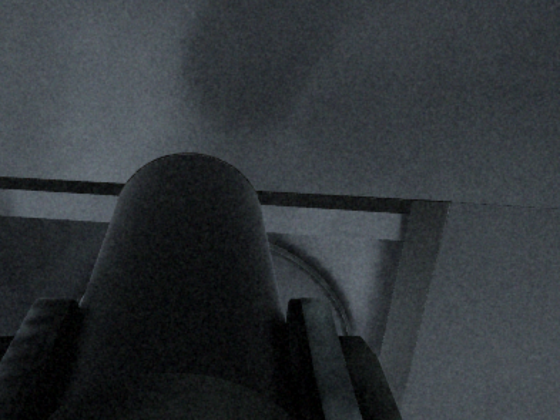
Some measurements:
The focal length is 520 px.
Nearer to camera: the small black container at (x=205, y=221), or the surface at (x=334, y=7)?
small black container at (x=205, y=221)
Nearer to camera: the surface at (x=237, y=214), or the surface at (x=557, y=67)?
surface at (x=237, y=214)
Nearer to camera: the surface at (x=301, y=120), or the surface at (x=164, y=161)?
surface at (x=164, y=161)
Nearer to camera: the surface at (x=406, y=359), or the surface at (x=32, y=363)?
surface at (x=32, y=363)
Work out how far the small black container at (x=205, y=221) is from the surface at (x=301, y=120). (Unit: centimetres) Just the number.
9.2
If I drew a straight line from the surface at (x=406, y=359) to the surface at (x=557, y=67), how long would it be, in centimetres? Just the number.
13.4
